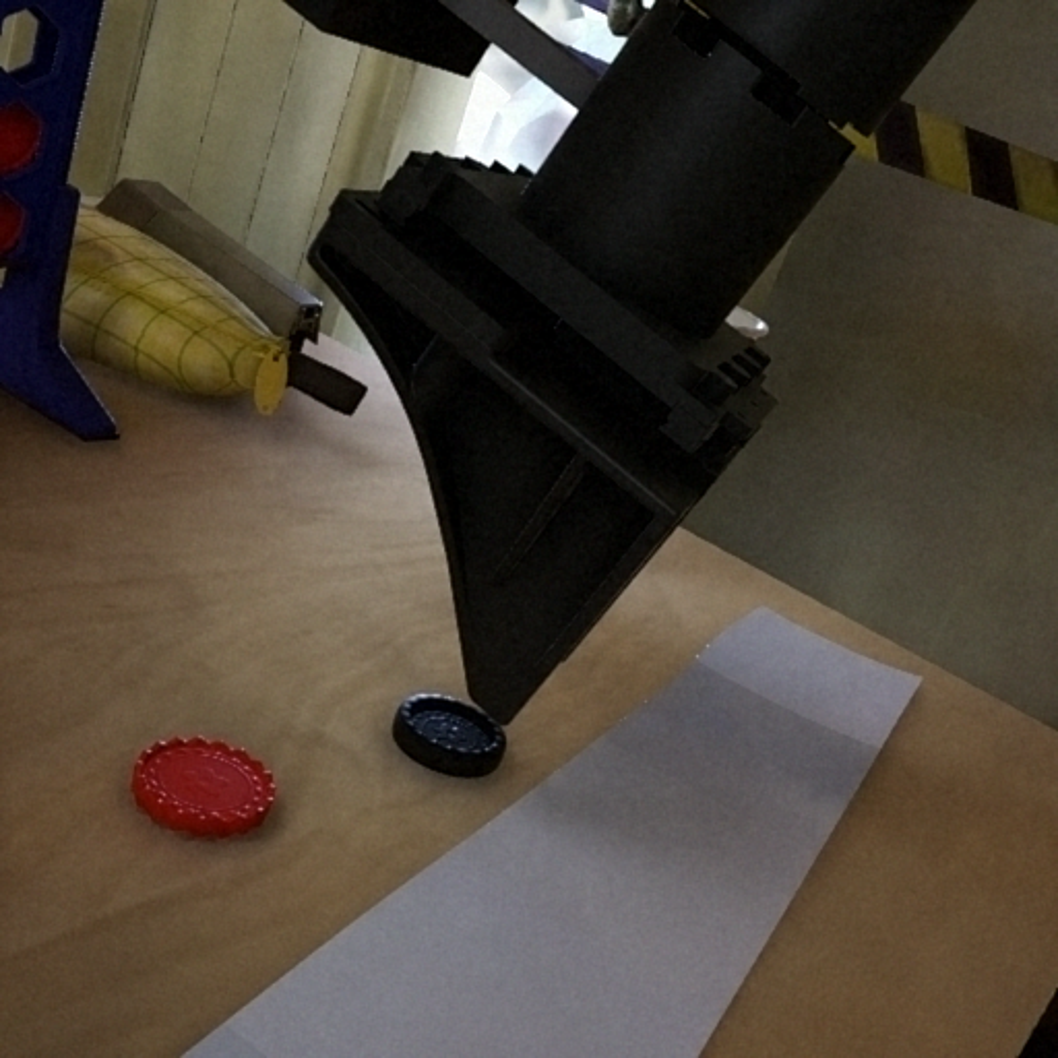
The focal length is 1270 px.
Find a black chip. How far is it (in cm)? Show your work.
Position in the image: (457, 747)
Endpoints: (394, 718), (504, 754)
Size in pixels = √((504 − 394)² + (754 − 718)²) = 116 px
Physical size ≈ 3.1 cm
Distance = focal length × physical size ÷ size in pixels = 1270 × 3.1 ÷ 116 = 33.9 cm
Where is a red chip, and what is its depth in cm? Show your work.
Position in the image: (199, 790)
Endpoints: (134, 766), (270, 807)
Size in pixels = √((270 − 134)² + (807 − 766)²) = 142 px
Physical size ≈ 3.2 cm
Distance = focal length × physical size ÷ size in pixels = 1270 × 3.2 ÷ 142 = 28.6 cm
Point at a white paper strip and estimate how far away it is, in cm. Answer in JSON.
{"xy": [701, 784], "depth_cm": 37.7}
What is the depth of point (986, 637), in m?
2.083
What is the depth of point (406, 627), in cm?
41.2
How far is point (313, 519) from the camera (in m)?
0.470
